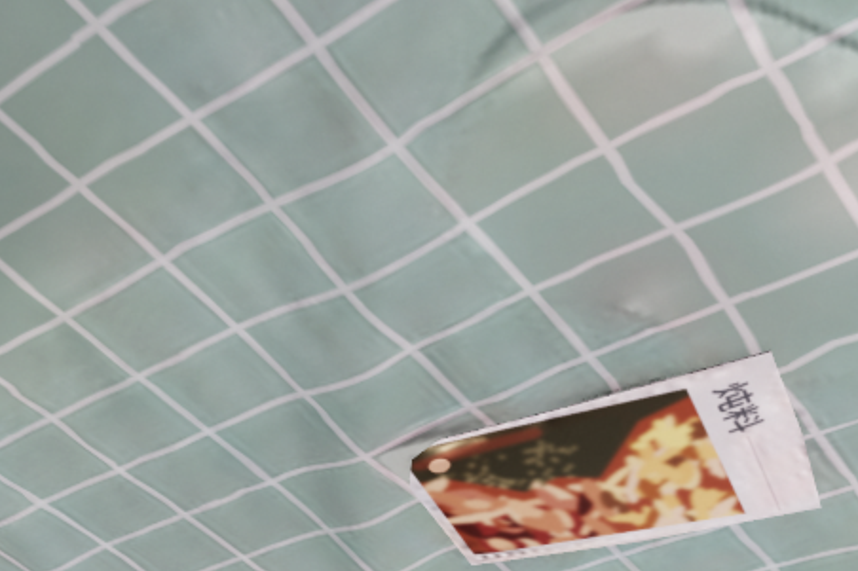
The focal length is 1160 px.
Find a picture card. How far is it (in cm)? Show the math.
Pixel: (612, 492)
Edge pixels: (436, 521), (798, 428)
Size in pixels = sqrt((798 - 436)**2 + (521 - 428)**2) = 374 px
Physical size ~ 14.1 cm
Depth = focal length * physical size / size in pixels = 1160 * 14.1 / 374 = 43.7 cm
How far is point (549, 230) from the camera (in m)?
0.355
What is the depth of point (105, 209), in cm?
36.7
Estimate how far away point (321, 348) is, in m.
0.398
